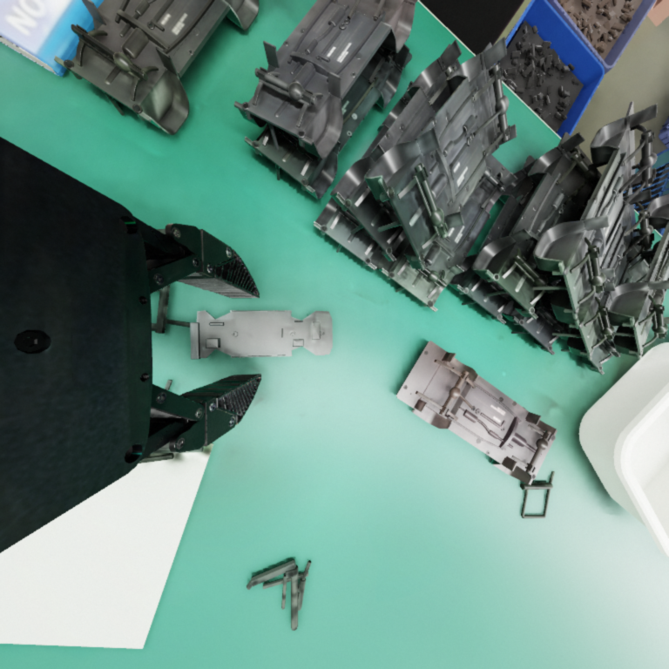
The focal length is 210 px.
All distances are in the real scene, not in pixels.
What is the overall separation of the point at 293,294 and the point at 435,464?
253mm

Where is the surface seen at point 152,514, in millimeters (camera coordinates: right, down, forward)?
(-166, 164, 191)

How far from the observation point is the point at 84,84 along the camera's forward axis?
0.596 ft

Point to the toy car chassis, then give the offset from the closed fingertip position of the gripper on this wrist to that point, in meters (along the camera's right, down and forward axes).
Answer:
(302,111), offset (0.054, -0.166, -0.036)

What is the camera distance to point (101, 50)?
0.515ft

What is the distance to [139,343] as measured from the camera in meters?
0.07

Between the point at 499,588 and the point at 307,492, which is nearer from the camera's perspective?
the point at 307,492

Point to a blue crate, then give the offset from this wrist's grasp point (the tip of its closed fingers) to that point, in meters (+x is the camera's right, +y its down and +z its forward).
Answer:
(568, 44), offset (1.034, -1.186, 0.665)

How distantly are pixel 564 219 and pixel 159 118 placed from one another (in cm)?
39.6

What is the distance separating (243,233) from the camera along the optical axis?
0.675 feet

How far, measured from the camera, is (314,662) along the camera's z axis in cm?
22.1

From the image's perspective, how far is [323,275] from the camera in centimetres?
22.0

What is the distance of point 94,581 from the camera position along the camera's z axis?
183mm

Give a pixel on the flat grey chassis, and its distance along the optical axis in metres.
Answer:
(315, 335), 0.212 metres

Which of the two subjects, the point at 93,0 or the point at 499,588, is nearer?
the point at 93,0

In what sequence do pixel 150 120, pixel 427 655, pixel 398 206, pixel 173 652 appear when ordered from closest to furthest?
pixel 398 206 < pixel 150 120 < pixel 173 652 < pixel 427 655

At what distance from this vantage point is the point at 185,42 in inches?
6.89

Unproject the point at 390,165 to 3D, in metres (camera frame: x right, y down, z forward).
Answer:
(0.040, -0.121, 0.150)

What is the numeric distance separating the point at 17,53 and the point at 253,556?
0.49 meters

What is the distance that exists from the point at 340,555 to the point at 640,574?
0.47 m
